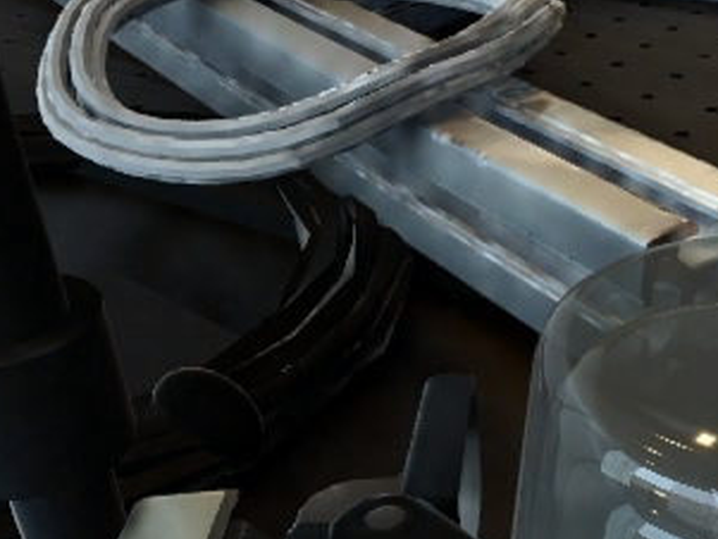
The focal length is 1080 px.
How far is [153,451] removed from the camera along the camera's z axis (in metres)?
0.227

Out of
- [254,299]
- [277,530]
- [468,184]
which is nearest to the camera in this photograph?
[277,530]

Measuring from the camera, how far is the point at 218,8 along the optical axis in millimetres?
366

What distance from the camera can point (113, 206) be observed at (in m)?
0.361

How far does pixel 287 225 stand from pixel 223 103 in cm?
7.4

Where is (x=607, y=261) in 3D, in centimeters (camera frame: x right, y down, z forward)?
(5.2, -0.2, 22.3)

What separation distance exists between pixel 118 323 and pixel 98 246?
0.220ft

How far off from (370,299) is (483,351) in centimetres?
3.1

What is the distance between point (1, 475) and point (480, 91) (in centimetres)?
18.2

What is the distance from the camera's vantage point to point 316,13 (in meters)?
0.359

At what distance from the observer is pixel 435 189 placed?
0.978ft

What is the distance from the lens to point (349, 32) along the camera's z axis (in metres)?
0.341

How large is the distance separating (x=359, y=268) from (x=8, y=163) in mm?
157

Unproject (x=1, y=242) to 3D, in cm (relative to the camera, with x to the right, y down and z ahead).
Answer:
(-4.0, -0.3, 13.3)

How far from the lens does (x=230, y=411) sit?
0.230 meters

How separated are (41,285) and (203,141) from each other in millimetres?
140

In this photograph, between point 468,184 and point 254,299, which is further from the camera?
point 254,299

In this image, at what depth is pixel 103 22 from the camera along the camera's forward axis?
1.117 feet

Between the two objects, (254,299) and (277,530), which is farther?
(254,299)

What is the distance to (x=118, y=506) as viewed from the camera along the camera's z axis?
160 millimetres

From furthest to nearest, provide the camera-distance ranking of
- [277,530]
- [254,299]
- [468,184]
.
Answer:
1. [254,299]
2. [468,184]
3. [277,530]

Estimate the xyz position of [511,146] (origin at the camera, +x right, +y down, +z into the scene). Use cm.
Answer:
(3.6, -2.9, 25.6)
